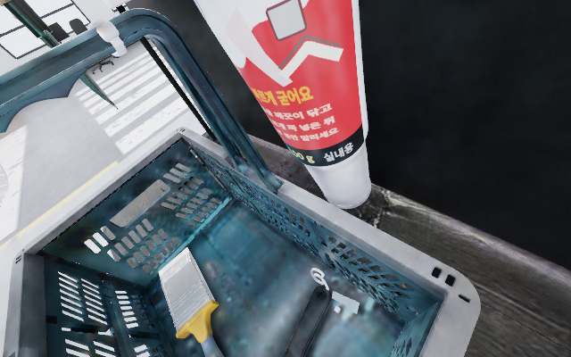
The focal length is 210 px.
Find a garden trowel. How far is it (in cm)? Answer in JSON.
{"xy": [28, 20], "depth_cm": 23.0}
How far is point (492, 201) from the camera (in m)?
0.192
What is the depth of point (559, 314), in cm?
17.4
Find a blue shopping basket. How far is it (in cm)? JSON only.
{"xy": [278, 258], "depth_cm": 27.2}
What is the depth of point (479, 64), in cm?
13.0
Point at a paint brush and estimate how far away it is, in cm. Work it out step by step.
Location: (194, 316)
Edge pixels: (170, 312), (214, 299)
Size in the image = sqrt((214 - 170)^2 + (312 - 299)^2) = 46 px
Physical size: about 5.5 cm
Distance from the camera = focal length * physical size / size in the image = 210 * 5.5 / 46 = 25.1 cm
